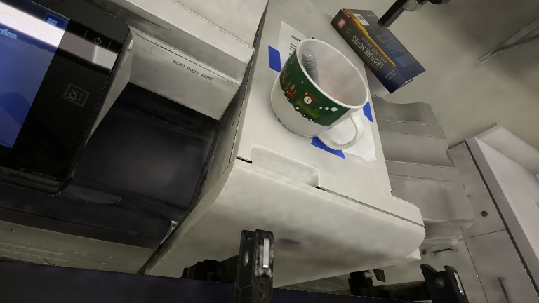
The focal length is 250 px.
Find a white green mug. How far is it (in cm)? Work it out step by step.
Position in the image: (336, 78)
Edges: (305, 136), (345, 56)
Size in pixels = sqrt((345 - 305)^2 + (136 - 56)^2) = 89 px
Physical size: about 13.5 cm
Depth = focal length * physical size / size in pixels = 250 * 13.5 / 89 = 37.9 cm
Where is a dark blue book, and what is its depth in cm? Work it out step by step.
Position in the image: (374, 43)
Edges: (345, 8), (408, 82)
Size in pixels = sqrt((408 - 345)^2 + (82 - 8)^2) = 97 px
Physical size: about 24.3 cm
Depth = focal length * physical size / size in pixels = 250 * 24.3 / 97 = 62.6 cm
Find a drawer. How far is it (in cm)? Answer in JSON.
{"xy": [515, 281], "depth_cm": 92.8}
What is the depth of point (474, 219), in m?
0.506
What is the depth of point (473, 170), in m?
1.187
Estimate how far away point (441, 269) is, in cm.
115.6
